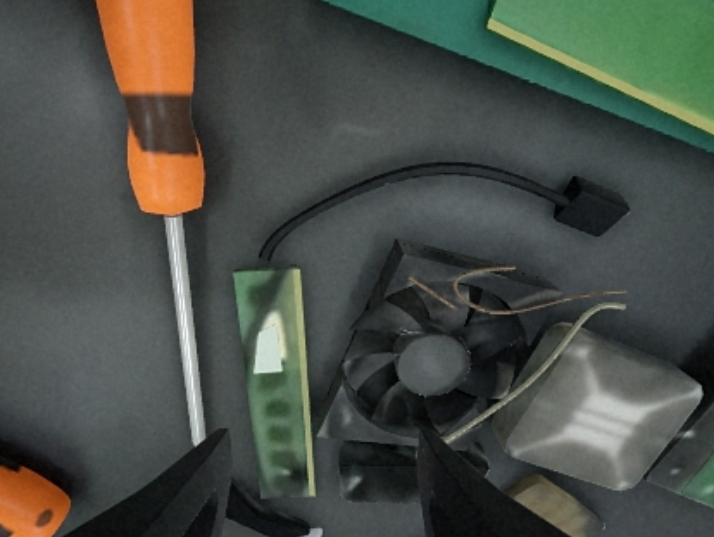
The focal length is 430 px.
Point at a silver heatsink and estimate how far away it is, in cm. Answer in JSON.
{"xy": [564, 422], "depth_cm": 20.3}
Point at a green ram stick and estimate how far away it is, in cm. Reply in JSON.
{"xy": [264, 337], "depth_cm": 20.3}
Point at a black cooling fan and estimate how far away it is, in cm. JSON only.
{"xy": [416, 342], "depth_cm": 18.9}
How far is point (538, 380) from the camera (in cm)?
19.9
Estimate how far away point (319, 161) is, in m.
0.18
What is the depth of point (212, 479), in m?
0.10
